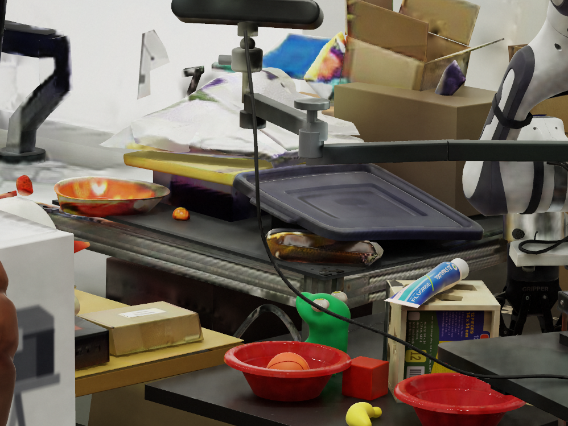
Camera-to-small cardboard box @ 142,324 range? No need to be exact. Approximately 4.0 meters.
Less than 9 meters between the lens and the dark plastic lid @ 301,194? Yes.
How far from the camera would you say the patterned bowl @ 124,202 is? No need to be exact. Approximately 4.5 meters.
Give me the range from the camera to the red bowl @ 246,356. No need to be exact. Approximately 3.9 meters.
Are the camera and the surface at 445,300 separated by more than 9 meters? No.
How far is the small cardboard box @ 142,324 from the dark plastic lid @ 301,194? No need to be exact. Approximately 0.6 meters.
